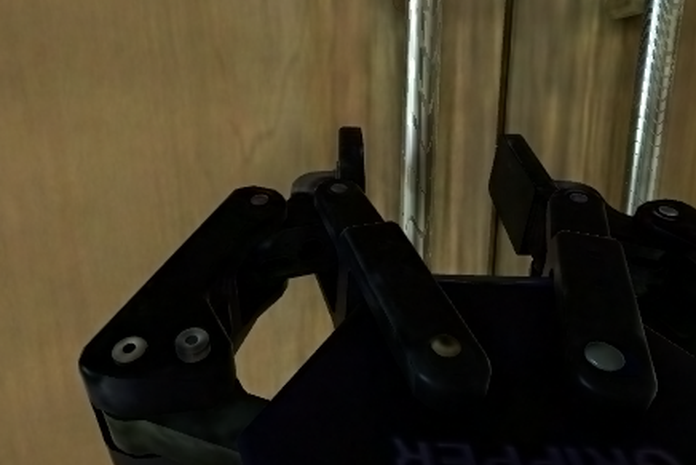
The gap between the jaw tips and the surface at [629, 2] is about four inches.
